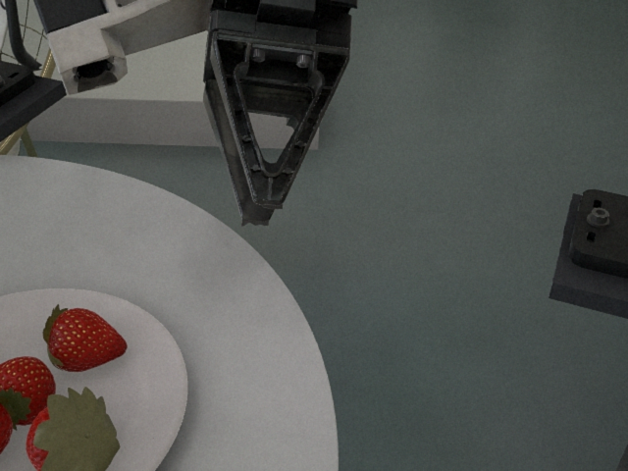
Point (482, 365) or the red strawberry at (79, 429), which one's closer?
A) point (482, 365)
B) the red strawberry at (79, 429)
B

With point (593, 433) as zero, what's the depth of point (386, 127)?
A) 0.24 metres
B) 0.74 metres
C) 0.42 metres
B

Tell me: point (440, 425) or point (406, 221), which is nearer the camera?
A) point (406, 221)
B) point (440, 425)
B

